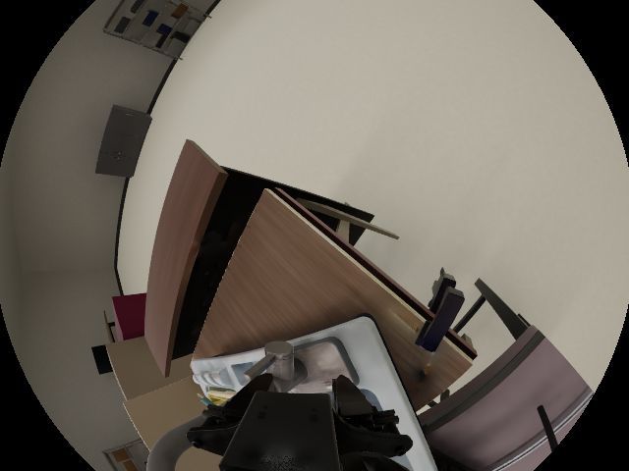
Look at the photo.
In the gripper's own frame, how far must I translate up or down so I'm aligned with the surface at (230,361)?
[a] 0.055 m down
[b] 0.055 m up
[a]
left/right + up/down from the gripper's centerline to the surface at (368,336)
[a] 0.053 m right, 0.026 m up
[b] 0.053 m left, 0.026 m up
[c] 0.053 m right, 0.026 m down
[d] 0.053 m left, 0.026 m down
[a]
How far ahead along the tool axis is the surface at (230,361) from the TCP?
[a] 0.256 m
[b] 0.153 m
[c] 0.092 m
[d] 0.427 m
[b]
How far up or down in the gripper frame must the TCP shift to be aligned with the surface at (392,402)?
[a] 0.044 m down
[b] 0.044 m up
[a]
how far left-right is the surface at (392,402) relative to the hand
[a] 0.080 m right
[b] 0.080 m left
[a]
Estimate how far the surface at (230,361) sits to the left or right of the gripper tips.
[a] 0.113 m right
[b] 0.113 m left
[b]
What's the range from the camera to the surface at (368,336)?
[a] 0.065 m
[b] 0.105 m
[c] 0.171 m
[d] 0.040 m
[c]
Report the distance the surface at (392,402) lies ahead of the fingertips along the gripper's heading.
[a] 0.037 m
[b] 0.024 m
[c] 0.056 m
[a]
